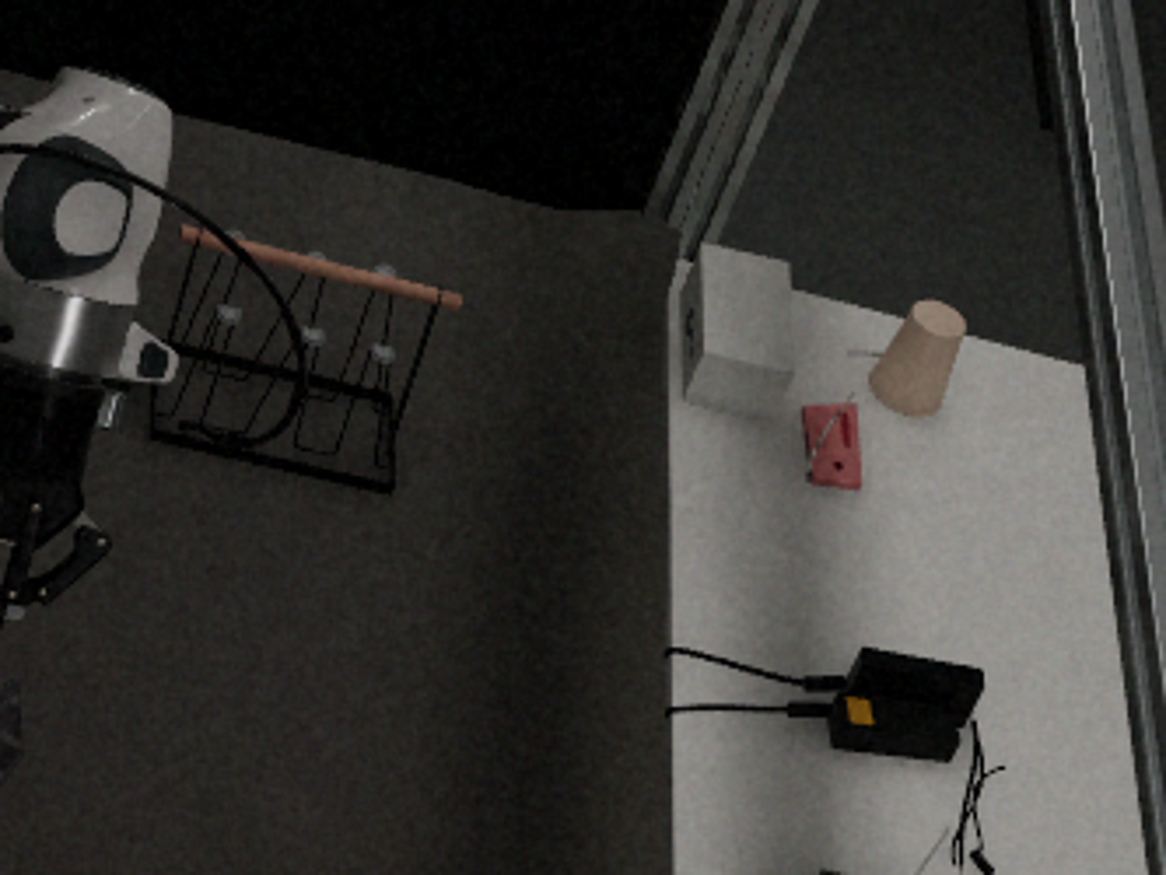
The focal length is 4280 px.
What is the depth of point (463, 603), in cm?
369.8
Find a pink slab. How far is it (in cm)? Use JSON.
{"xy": [845, 463], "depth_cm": 400.1}
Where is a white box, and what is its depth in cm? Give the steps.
Position in the image: (716, 369)
Opposite edges: (680, 332), (791, 332)
Size in the image = 791 - 680 = 111 px
Real size ≈ 10.7 cm
Distance = focal length × real size / size in the image = 4280 × 10.7 / 111 = 412.6 cm
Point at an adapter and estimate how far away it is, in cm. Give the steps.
Position in the image: (891, 680)
Opposite edges: (854, 662), (976, 700)
Size in the image = √((976 - 854)² + (700 - 662)²) = 128 px
Real size ≈ 11.7 cm
Distance = focal length × real size / size in the image = 4280 × 11.7 / 128 = 391.2 cm
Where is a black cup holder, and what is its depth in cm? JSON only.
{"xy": [425, 295], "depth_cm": 369.1}
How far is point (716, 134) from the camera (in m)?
4.08
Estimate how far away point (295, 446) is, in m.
3.77
